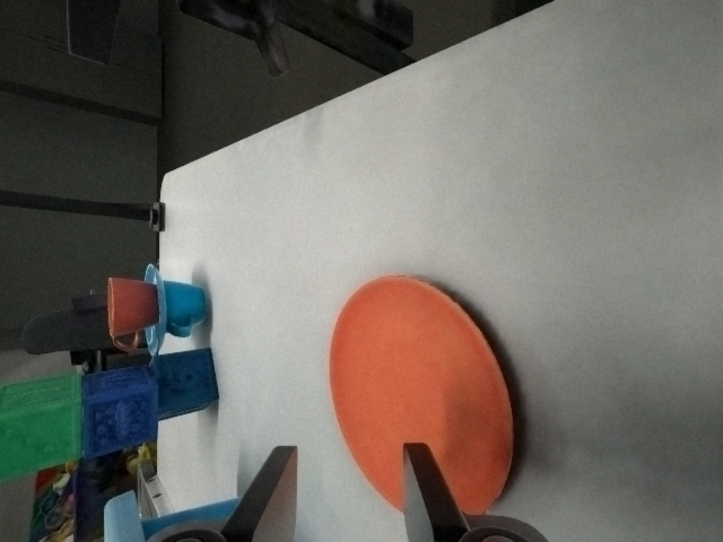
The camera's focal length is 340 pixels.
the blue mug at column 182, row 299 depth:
35.3 cm.
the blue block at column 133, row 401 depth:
29.7 cm.
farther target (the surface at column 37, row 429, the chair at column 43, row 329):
The chair at column 43, row 329.
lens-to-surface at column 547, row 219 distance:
10.5 cm.
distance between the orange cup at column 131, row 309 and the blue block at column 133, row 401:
8.4 cm.
